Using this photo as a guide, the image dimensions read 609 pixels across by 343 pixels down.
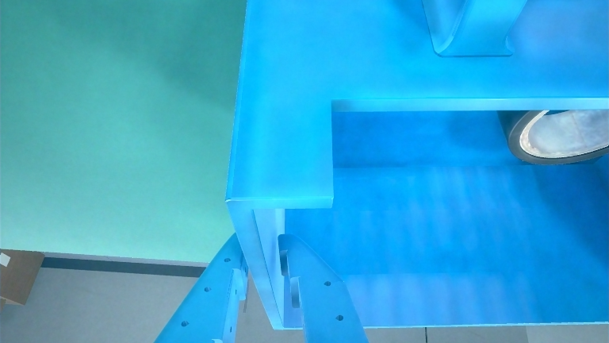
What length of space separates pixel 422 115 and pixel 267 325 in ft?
5.612

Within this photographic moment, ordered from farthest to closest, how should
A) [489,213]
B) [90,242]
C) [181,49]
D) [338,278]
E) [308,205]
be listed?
[90,242] → [489,213] → [181,49] → [338,278] → [308,205]

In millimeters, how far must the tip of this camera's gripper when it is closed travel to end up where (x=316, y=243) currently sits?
59

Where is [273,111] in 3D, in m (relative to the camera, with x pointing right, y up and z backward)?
(-0.005, 0.011, -0.075)

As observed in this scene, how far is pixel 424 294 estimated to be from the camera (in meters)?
0.172

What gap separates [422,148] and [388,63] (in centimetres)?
11.5

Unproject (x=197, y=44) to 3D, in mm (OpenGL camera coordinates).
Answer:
(-42, 50, -164)

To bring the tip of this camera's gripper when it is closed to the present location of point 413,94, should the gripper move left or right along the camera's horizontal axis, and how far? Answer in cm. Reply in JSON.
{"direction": "right", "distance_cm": 2.1}

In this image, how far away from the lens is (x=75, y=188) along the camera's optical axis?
29.1 centimetres

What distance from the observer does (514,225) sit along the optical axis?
0.618 ft

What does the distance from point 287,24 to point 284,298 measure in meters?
0.119

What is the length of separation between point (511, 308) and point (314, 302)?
0.369 ft

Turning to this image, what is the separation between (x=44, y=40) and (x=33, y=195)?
18.3 cm

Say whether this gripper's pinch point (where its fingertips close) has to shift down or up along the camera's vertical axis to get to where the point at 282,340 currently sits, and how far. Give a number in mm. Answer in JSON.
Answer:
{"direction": "down", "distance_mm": 673}

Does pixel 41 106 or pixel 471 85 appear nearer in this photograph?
pixel 471 85

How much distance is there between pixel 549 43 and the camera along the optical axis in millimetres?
84

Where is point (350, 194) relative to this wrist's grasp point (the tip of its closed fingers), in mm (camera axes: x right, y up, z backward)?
(22, 7, -70)

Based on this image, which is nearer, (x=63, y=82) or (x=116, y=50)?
(x=116, y=50)

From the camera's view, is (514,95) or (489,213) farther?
(489,213)

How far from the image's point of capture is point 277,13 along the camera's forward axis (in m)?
0.087

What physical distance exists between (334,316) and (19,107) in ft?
0.665

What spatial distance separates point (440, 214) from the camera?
190 mm

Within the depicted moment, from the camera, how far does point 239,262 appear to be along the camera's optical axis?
0.108 m

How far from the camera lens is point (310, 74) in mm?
79

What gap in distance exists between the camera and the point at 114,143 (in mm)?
234

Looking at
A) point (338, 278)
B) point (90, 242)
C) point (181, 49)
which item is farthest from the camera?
point (90, 242)

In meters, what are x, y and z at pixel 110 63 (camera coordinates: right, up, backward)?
(-0.083, 0.046, -0.177)
